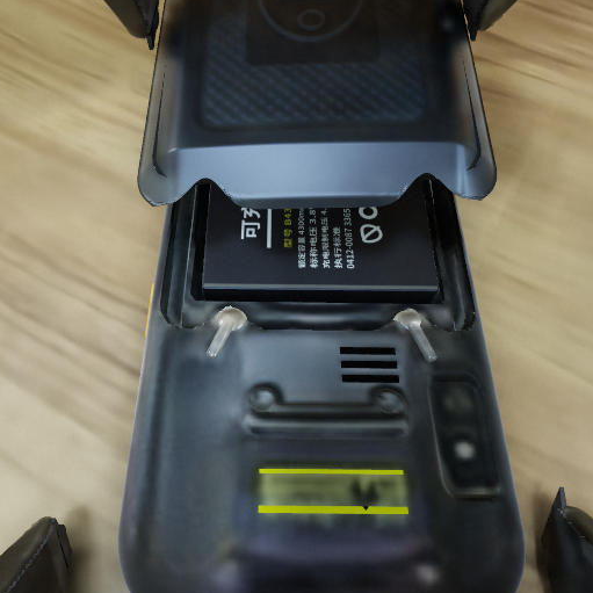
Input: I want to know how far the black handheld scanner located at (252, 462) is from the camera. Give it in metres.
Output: approximately 0.082 m
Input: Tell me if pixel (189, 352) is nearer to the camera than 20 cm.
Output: yes
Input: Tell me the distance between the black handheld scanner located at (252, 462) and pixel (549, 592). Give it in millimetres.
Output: approximately 69 mm
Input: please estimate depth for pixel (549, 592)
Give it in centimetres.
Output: approximately 10.4 cm
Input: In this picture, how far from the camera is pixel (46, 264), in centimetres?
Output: approximately 13.0 cm
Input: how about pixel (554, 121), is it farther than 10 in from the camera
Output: no
